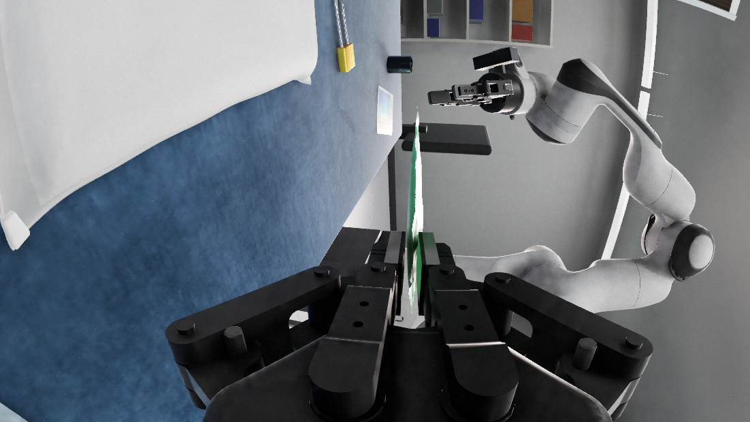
How far would the fingers have to move in a straight line to touch the yellow padlock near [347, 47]? [cm] Write numbers in words.
Answer: thirty-four centimetres
